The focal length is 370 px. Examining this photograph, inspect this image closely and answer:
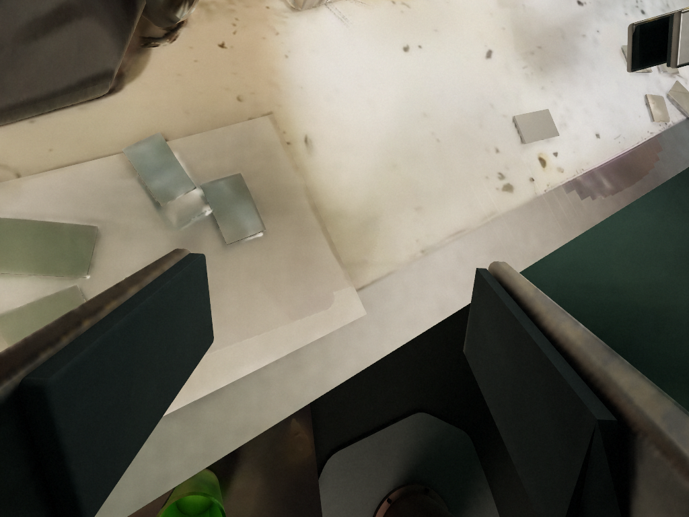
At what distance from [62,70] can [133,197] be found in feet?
0.196

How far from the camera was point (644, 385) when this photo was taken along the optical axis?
0.040 meters

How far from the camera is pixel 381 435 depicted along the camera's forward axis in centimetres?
90.7

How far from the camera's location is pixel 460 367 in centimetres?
103.0

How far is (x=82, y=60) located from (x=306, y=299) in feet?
0.477

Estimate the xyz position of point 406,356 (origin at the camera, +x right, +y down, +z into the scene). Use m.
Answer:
(0.165, 0.260, 0.990)

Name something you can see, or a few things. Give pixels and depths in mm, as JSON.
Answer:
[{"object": "plate", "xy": [150, 153], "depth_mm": 178}, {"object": "grey rectangular slab", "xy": [539, 120], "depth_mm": 263}, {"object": "thin rectangular sheet", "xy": [288, 266], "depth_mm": 189}]

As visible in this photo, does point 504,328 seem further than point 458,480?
No

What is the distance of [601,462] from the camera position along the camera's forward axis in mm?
38

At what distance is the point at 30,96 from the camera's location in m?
0.163

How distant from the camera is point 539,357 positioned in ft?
0.162

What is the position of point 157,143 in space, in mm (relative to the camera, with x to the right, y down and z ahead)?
(-91, -55, 180)

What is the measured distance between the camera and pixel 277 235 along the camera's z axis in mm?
191

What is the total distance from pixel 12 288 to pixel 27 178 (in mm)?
48

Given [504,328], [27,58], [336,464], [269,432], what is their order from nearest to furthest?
[504,328] < [27,58] < [269,432] < [336,464]

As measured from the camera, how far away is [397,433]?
0.920 metres

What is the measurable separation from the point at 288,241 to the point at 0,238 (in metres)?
0.120

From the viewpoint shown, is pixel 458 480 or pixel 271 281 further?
pixel 458 480
